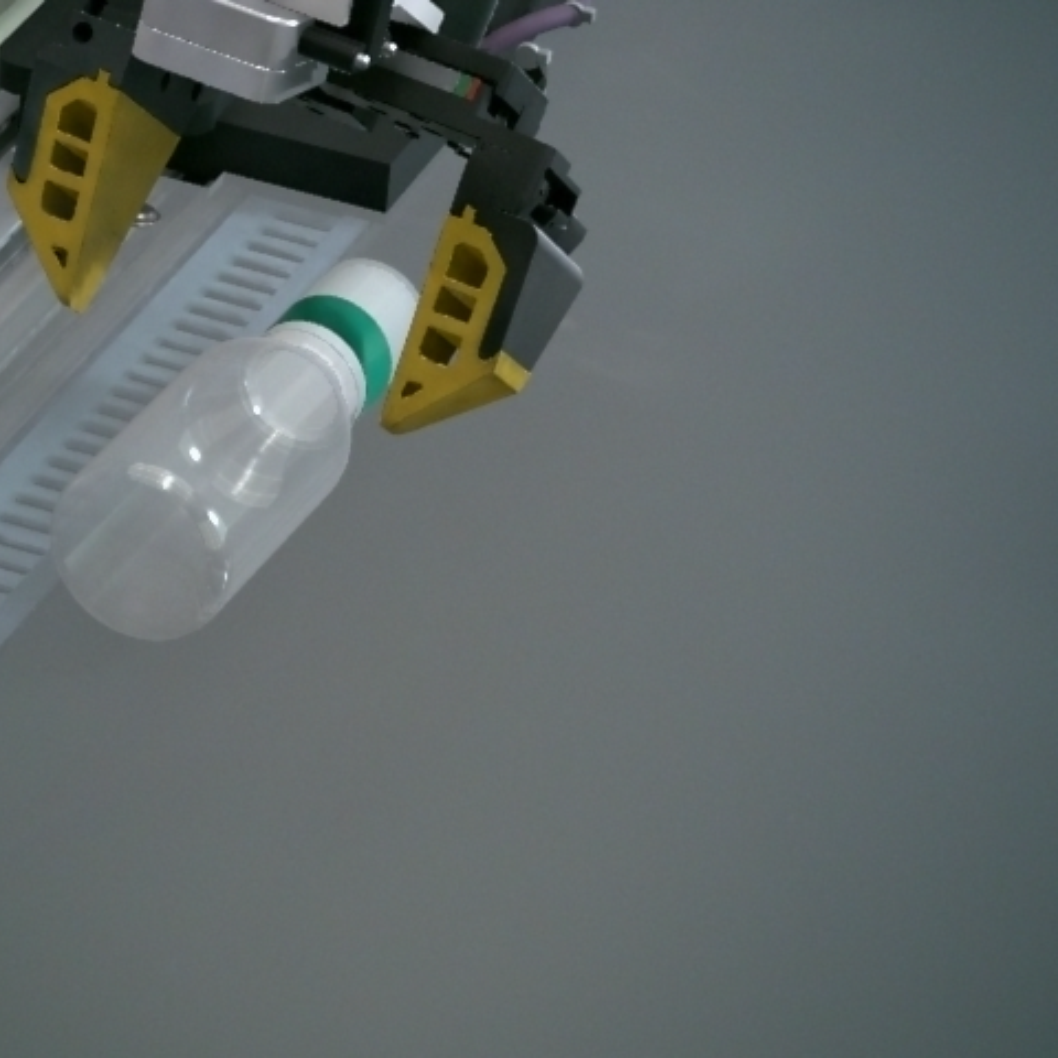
From where the picture was taken, the clear plastic bottle @ column 201, row 474 is about 145 cm away.
To grasp the clear plastic bottle @ column 201, row 474, the gripper must open about 5 cm.
